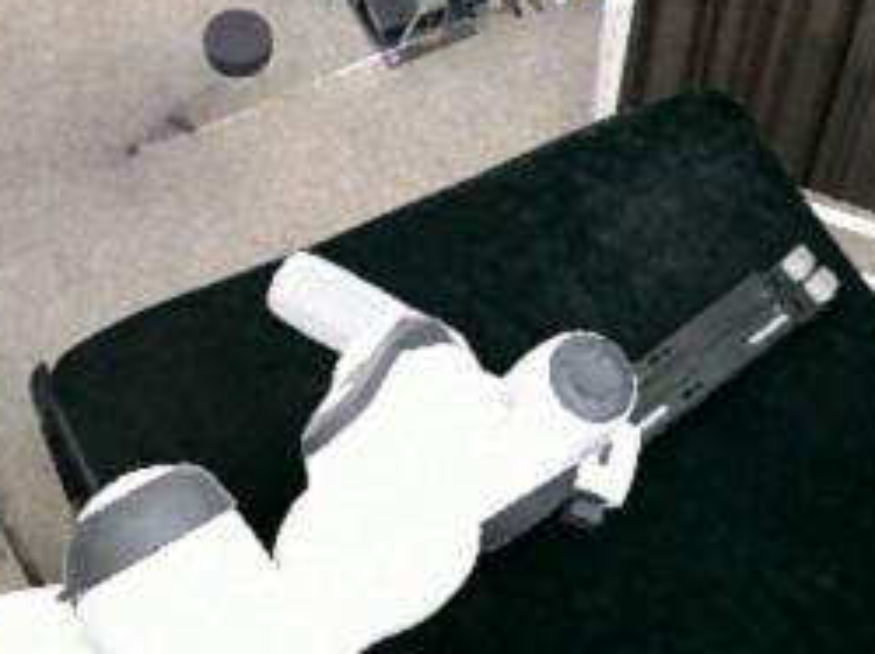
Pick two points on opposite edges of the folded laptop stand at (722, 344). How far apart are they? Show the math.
Physical size ≈ 6.5 cm
Endpoints: (699, 314), (741, 369)
Size in the image = √((741 − 699)² + (369 − 314)²) = 69 px
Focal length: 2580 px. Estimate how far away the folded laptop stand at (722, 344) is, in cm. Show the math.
Distance = focal length × physical size / size in the image = 2580 × 6.5 / 69 = 243.0 cm
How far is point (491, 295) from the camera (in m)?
2.37
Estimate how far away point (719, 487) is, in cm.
228.7
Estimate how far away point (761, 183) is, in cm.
244.3
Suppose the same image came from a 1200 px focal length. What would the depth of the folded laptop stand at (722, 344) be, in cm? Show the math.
Distance = focal length × physical size / size in the image = 1200 × 6.5 / 69 = 113.0 cm
